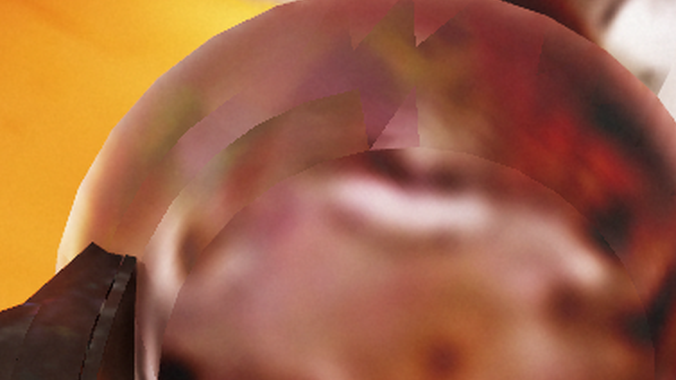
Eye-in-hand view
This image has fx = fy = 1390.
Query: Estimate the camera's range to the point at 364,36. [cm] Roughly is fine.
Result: 12 centimetres
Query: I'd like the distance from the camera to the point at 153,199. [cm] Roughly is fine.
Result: 12 centimetres
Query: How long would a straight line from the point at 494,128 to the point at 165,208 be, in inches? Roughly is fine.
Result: 1 inch
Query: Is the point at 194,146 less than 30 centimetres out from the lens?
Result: Yes
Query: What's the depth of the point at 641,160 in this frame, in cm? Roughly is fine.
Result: 12 centimetres
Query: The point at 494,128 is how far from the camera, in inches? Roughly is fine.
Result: 4 inches
